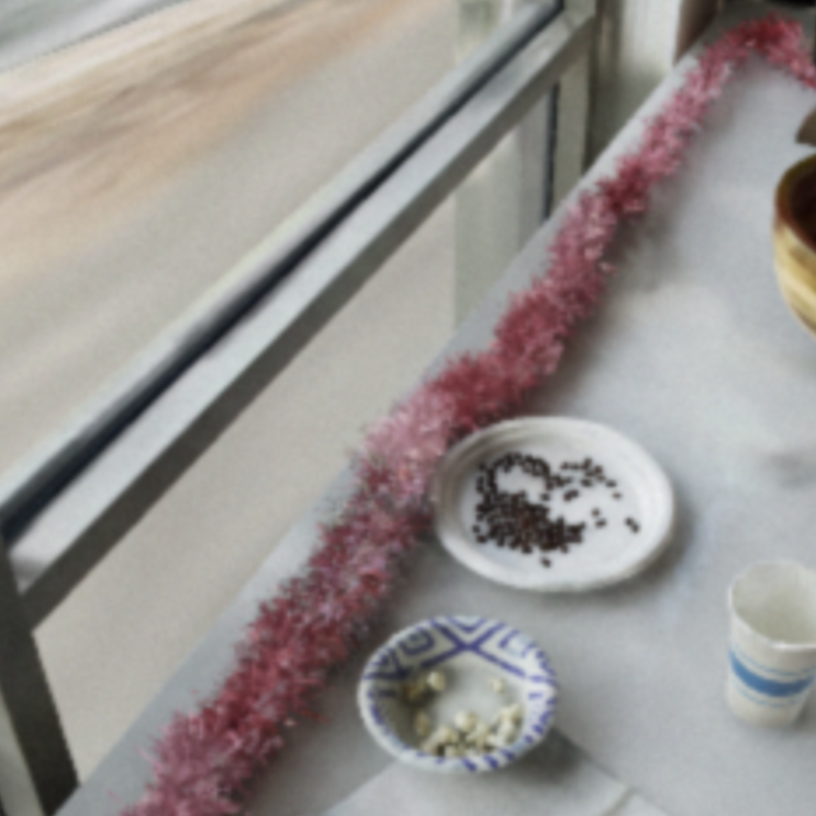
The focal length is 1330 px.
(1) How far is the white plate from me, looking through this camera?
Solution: The white plate has a depth from the camera of 1155 mm.
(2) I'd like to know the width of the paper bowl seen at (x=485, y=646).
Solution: Measured across, the paper bowl seen at (x=485, y=646) comes to 151 mm.
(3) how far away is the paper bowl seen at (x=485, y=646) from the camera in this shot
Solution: Looking through the camera, the paper bowl seen at (x=485, y=646) is about 1054 mm away.
